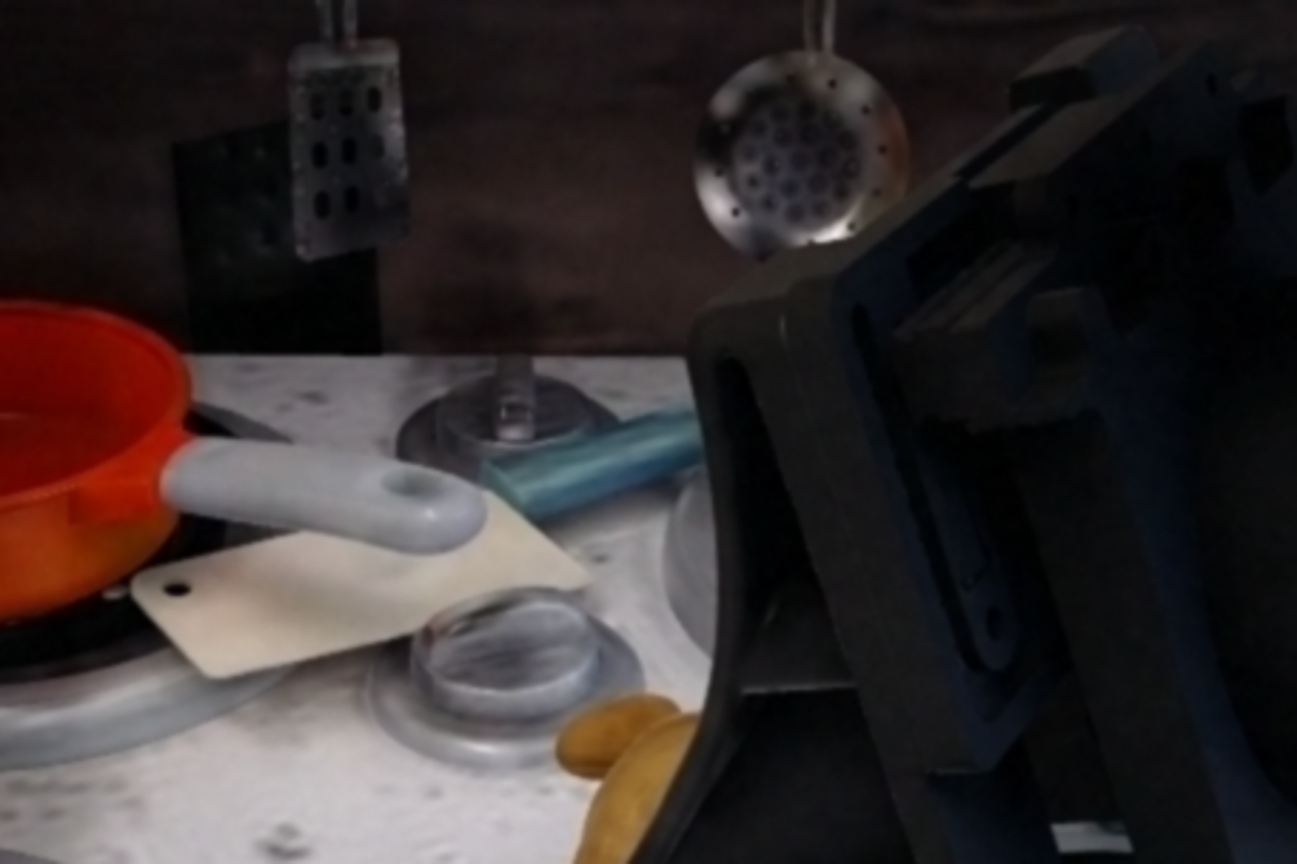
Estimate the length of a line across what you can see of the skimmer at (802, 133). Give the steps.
Real size ≈ 4.4 cm
Edges: (698, 195), (880, 88)
Apparent size = √((880 − 698)² + (195 − 88)²) = 211 px
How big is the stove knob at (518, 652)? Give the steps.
Real size ≈ 3.6 cm
Edges: (410, 652), (597, 652)
Apparent size = 597 − 410 = 187 px
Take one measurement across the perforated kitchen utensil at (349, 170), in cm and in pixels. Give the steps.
Real size ≈ 4.5 cm
Edges: (343, 40), (353, 250)
Apparent size = √((353 − 343)² + (250 − 40)²) = 210 px
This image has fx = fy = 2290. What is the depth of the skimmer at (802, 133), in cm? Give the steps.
Distance = focal length × real size / apparent size = 2290 × 4.4 / 211 = 47.8 cm
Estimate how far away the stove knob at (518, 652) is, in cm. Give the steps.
Distance = focal length × real size / apparent size = 2290 × 3.6 / 187 = 44.1 cm
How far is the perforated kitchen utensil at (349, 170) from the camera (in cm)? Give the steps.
Distance = focal length × real size / apparent size = 2290 × 4.5 / 210 = 49.1 cm
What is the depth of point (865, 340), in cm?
20.8
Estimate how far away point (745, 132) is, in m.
0.488
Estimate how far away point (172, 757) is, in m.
0.430
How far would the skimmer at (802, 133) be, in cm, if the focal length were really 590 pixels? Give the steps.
Distance = focal length × real size / apparent size = 590 × 4.4 / 211 = 12.3 cm
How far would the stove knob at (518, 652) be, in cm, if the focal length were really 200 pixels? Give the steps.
Distance = focal length × real size / apparent size = 200 × 3.6 / 187 = 3.9 cm
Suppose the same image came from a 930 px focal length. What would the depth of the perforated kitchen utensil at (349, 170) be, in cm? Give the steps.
Distance = focal length × real size / apparent size = 930 × 4.5 / 210 = 19.9 cm
